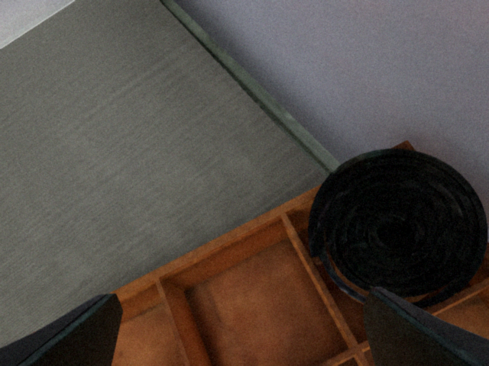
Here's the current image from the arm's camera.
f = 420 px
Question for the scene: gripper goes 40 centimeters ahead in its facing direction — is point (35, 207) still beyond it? no
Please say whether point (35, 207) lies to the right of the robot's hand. no
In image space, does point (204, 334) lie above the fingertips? no
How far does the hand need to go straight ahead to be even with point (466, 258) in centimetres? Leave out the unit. 3.9
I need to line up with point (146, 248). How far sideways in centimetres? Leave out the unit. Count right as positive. -6.9
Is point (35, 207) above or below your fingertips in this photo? above
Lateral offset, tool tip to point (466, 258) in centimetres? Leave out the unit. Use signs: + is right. 10.5
